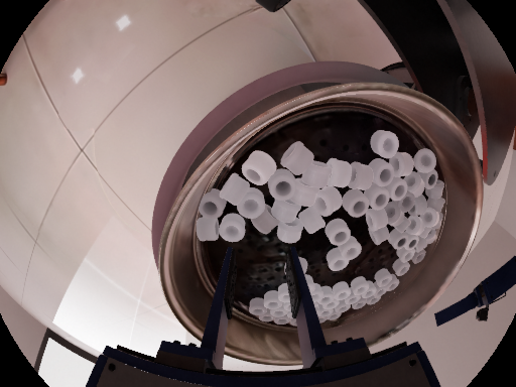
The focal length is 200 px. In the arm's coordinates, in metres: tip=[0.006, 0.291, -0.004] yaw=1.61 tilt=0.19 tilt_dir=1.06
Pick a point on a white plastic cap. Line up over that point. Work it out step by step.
White plastic cap: pixel (230, 229)
Going straight down, the gripper lands at: (254, 229)
Gap right in the picture: about -0.023 m
Gap up in the picture: about 0.010 m
Picture right, in the arm's axes = (cos(yaw), sin(yaw)) = (cos(1.61), sin(1.61)) = (-0.039, 0.999)
Picture up, in the arm's axes = (-sin(yaw), cos(yaw)) = (-0.999, -0.039)
Move = gap right * picture right + gap up * picture up = -0.023 * (-0.039, 0.999) + 0.010 * (-0.999, -0.039) = (-0.009, -0.023) m
New position = tip + move = (0.006, 0.291) + (-0.009, -0.023) = (-0.003, 0.268) m
Distance to move = sqrt((-0.009)^2 + (-0.023)^2) = 0.025 m
Lined up before the move (within 0.02 m)? 0.025 >= 0.02, so no
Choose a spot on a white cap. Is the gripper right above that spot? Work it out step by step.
White cap: pixel (361, 175)
Going straight down, the gripper lands at: (254, 229)
Gap right in the picture: about 0.086 m
Gap up in the picture: about 0.066 m
Picture right, in the arm's axes = (cos(yaw), sin(yaw)) = (cos(1.61), sin(1.61)) = (-0.039, 0.999)
Picture up, in the arm's axes = (-sin(yaw), cos(yaw)) = (-0.999, -0.039)
Move = gap right * picture right + gap up * picture up = 0.086 * (-0.039, 0.999) + 0.066 * (-0.999, -0.039) = (-0.069, 0.083) m
New position = tip + move = (0.006, 0.291) + (-0.069, 0.083) = (-0.063, 0.374) m
Distance to move = sqrt((-0.069)^2 + 0.083^2) = 0.108 m
Lined up (within 0.02 m)? 0.108 >= 0.02, so no
